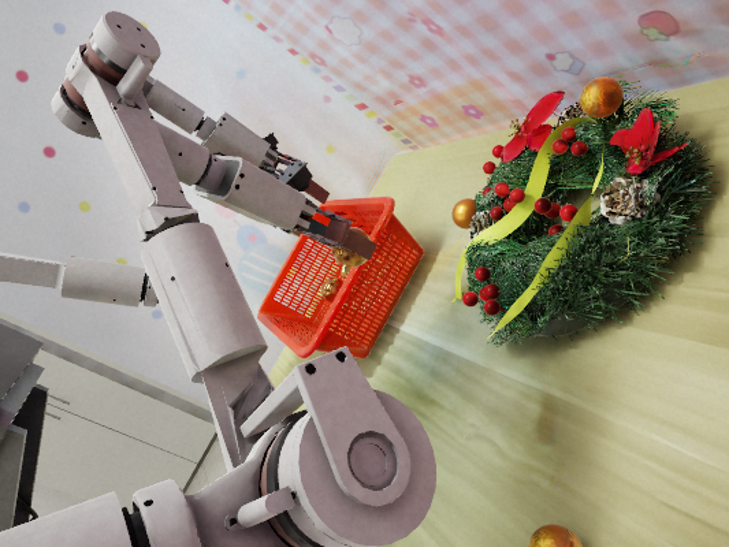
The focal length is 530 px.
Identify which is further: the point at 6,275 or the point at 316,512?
the point at 6,275

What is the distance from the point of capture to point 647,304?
1.568 feet

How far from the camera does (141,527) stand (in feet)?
0.75

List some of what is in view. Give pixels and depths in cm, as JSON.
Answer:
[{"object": "red plastic basket", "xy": [360, 212], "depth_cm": 92.5}, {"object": "gold ball ornament", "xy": [597, 103], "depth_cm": 52.0}]

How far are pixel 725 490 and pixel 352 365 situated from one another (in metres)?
0.28

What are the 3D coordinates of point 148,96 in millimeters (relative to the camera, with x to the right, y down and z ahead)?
(-300, -246, 730)

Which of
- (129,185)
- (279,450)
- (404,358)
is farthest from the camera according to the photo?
(404,358)

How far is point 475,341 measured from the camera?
644mm

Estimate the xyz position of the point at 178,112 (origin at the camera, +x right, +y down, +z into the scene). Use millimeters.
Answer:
(-264, -228, 747)

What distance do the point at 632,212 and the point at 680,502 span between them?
0.23 metres

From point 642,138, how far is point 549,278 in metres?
0.15

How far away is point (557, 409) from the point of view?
19.61 inches

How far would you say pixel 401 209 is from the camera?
1.02m

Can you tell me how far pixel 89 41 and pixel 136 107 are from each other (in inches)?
2.13

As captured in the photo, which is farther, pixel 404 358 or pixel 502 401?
pixel 404 358

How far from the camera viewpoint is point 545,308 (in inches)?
20.14

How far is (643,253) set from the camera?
18.23 inches

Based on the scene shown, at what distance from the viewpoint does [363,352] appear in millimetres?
823
